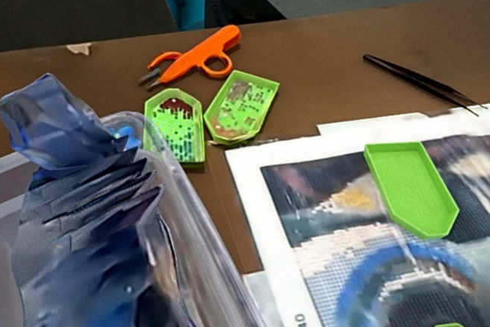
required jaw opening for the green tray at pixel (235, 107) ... 49 mm
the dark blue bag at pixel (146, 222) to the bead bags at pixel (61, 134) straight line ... 62 mm
